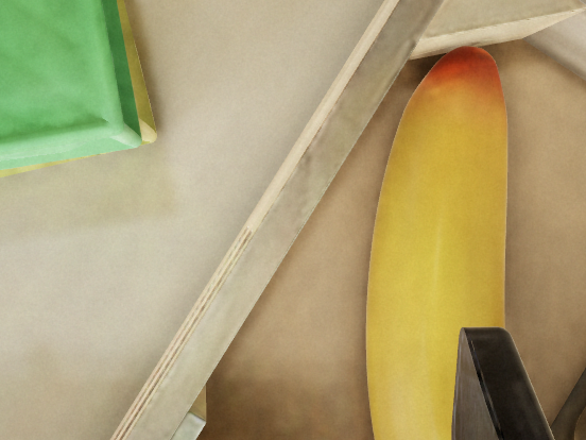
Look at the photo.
- What's the 3D distance the spot at pixel (326, 199) to the spot at pixel (156, 182)? In centimeters, please. Just the number.
= 4.8
- Say the depth of the spot at pixel (494, 4). In centimeters, please. Just the number.
= 22.6
- What distance separates the spot at pixel (536, 212) from the camera? In centimeters, please. Just the number.
= 27.9
- How distant is the spot at pixel (494, 4) from the spot at pixel (515, 138)? In centimeters, please. Just the number.
= 6.0
- Tell me the distance from the camera to the spot at pixel (156, 182). In centimeters, please. Just the number.
= 27.5
- From where this photo was taken, how far away is the spot at pixel (515, 138)? In centimeters, please. Just the number.
= 27.8
- please estimate depth for the spot at pixel (219, 9)
In centimeters, please. Just the number.
= 27.4
